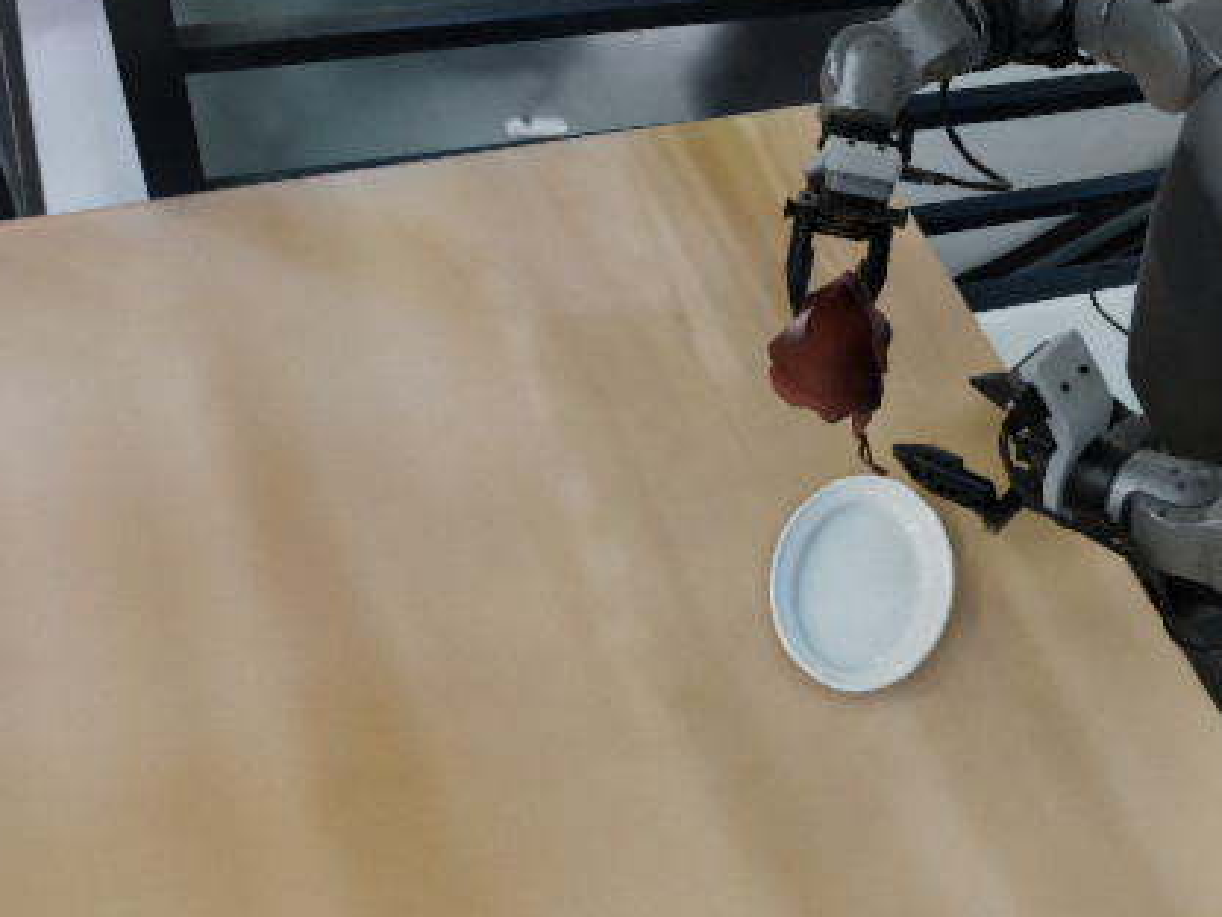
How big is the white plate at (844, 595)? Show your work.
True span ~ 13.1 cm
Opposite edges: (769, 583), (954, 583)
Span in pixels = 954 - 769 = 185 px
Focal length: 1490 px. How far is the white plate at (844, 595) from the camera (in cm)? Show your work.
Depth = focal length * true span / span in pixels = 1490 * 13.1 / 185 = 105.5 cm
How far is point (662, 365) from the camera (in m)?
1.132
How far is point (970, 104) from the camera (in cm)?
161.3
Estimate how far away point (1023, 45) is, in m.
1.087
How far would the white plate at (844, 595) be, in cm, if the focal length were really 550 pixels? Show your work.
Depth = focal length * true span / span in pixels = 550 * 13.1 / 185 = 38.9 cm
